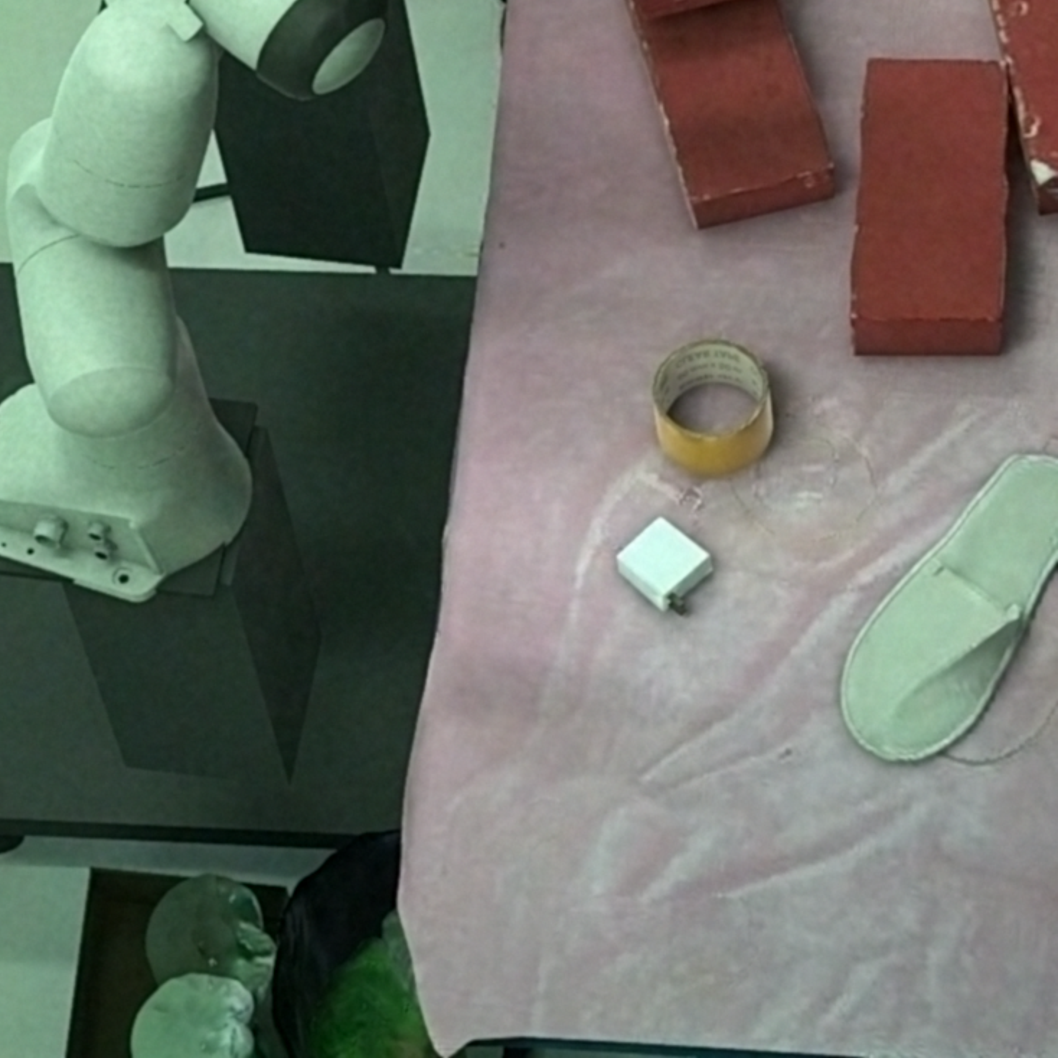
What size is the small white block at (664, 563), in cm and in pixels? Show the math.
Real size ≈ 5.6 cm
Edges: (635, 538), (691, 587)
Apparent size = √((691 - 635)² + (587 - 538)²) = 74 px
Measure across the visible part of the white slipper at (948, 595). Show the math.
Real size ≈ 10.0 cm
Edges: (908, 572), (1020, 639)
Apparent size = √((1020 - 908)² + (639 - 572)²) = 131 px
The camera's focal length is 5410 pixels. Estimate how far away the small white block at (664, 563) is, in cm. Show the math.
Depth = focal length × real size / apparent size = 5410 × 5.6 / 74 = 409.4 cm
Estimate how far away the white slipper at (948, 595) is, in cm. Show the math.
Depth = focal length × real size / apparent size = 5410 × 10.0 / 131 = 413.0 cm
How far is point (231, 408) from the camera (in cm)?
421.4
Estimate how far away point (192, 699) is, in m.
4.341
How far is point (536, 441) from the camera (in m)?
4.174
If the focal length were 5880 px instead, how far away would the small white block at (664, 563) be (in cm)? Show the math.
Depth = focal length × real size / apparent size = 5880 × 5.6 / 74 = 445.0 cm
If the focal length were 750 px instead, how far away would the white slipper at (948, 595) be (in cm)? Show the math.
Depth = focal length × real size / apparent size = 750 × 10.0 / 131 = 57.3 cm
